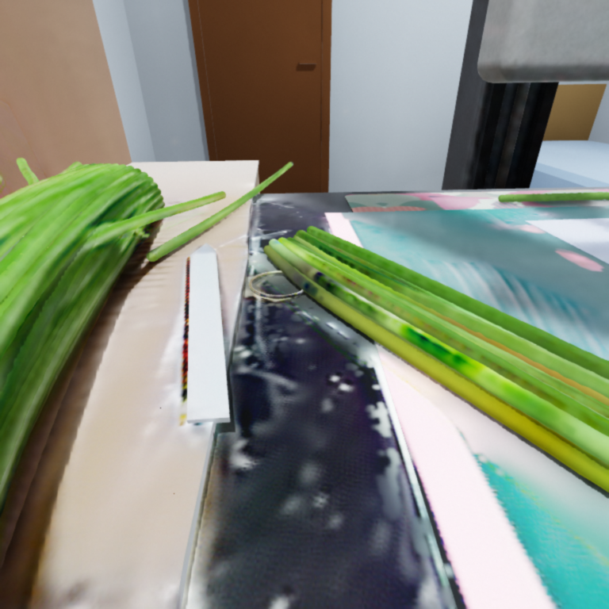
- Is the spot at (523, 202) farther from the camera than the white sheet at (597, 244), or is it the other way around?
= spot at (523, 202)
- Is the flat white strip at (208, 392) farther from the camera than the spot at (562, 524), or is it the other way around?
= flat white strip at (208, 392)
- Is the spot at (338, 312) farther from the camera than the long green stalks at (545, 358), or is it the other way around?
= spot at (338, 312)
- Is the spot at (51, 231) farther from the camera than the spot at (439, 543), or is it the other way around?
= spot at (51, 231)
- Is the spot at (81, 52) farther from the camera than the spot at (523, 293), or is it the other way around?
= spot at (81, 52)
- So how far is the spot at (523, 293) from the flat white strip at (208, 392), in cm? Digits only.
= 15.3
